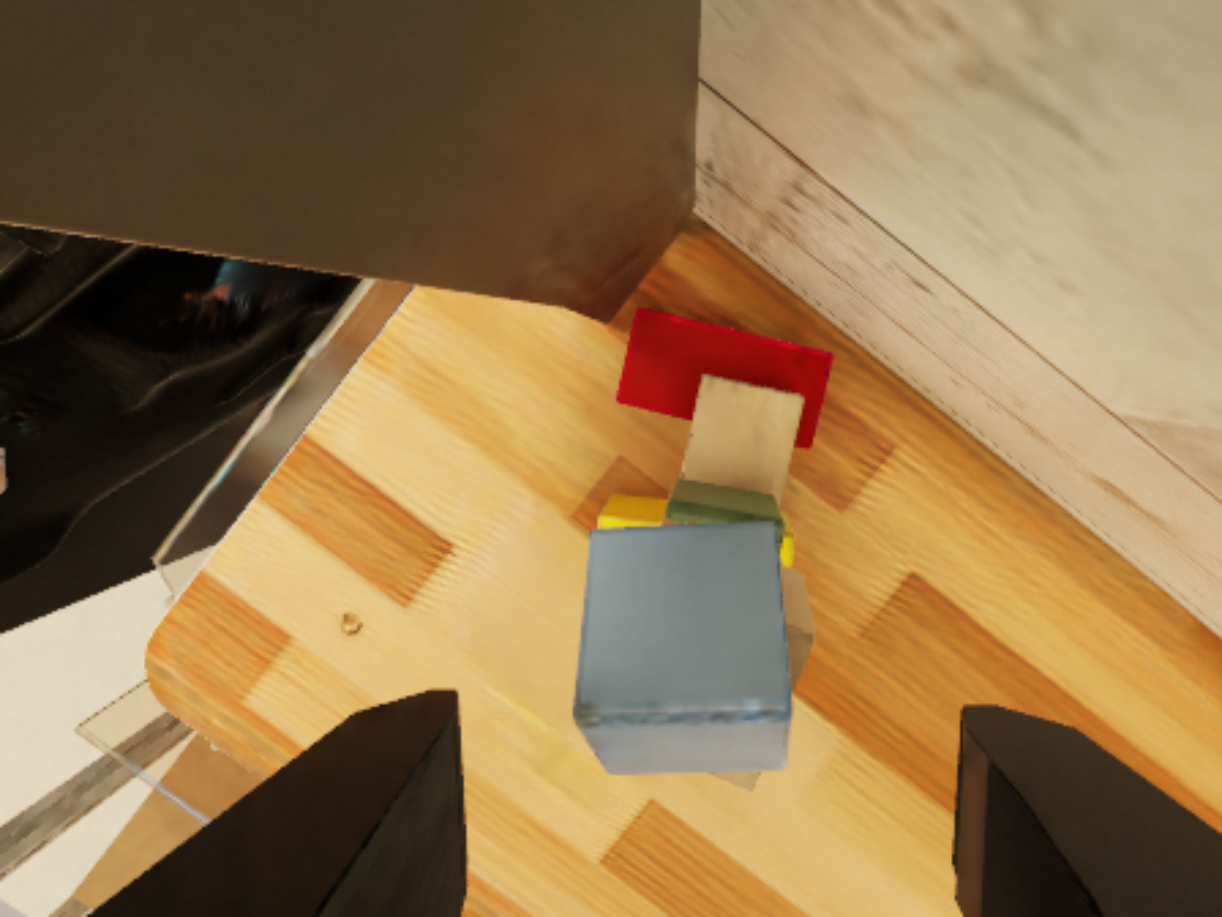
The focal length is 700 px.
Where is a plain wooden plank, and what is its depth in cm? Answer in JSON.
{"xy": [743, 424], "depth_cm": 19.2}
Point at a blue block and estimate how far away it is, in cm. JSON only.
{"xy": [686, 607], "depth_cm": 10.1}
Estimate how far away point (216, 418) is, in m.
0.442
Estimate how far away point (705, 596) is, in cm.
10.2
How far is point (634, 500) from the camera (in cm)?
23.1
